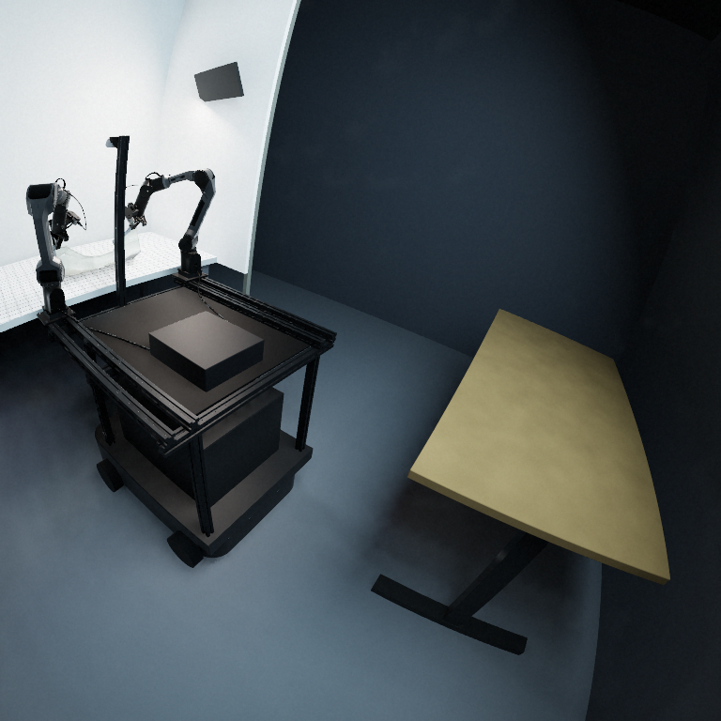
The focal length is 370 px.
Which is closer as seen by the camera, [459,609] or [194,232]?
[459,609]

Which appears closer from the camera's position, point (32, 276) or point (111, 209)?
point (32, 276)

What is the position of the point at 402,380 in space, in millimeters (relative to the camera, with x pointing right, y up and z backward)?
(287, -139, -2534)

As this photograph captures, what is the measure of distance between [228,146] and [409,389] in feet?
5.972

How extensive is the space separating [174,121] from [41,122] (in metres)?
0.758

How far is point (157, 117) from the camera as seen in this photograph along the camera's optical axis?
161.1 centimetres

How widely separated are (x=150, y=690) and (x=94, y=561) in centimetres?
52.7

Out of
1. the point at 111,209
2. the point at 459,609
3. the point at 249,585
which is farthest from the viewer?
the point at 111,209

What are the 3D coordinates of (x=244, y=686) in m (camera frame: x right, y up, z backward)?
(-0.356, -1.003, -0.788)

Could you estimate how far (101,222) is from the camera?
1653 mm

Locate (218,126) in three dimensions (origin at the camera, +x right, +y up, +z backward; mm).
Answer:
(-685, 1129, -1449)

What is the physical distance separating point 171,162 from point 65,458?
5.406 feet

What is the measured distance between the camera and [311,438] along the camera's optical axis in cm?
186.1

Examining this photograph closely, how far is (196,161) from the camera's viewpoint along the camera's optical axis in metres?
1.595

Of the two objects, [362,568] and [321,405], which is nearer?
[362,568]

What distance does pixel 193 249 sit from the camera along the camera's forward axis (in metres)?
1.389

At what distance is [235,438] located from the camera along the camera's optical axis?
1092mm

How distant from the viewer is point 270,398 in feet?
4.045

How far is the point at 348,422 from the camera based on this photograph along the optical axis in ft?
6.674

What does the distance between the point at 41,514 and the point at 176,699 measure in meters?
0.919

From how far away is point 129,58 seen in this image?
124.0cm

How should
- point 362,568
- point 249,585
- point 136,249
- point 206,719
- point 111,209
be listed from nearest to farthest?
point 206,719
point 249,585
point 362,568
point 136,249
point 111,209

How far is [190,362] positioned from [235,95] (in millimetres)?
1227
